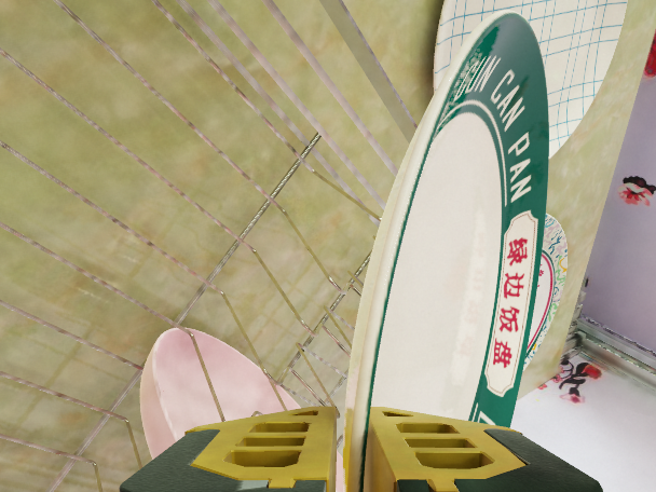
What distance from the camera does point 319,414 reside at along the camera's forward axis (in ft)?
0.416

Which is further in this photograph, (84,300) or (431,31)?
(431,31)

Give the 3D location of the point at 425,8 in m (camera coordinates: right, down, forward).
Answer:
(0.066, -0.160, 0.432)

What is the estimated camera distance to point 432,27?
0.443m

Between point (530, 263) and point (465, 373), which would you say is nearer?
point (465, 373)

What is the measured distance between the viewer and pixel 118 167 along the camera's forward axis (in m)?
0.334

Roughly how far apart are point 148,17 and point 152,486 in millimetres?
283

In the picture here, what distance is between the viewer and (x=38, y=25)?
0.284m

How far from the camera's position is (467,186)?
0.673ft

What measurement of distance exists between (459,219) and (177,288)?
0.763 ft

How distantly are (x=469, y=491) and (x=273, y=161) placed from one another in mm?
336

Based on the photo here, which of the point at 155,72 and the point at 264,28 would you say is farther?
the point at 264,28

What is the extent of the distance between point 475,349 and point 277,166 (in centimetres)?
20.0

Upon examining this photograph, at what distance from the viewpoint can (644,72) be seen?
2.540ft

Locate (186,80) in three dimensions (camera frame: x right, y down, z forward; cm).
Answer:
(-7.5, -8.7, 34.0)

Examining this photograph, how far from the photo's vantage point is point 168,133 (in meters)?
0.345

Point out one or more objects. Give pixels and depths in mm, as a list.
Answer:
- white plate (454,347): 220 mm

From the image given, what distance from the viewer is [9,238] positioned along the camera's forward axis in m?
0.313
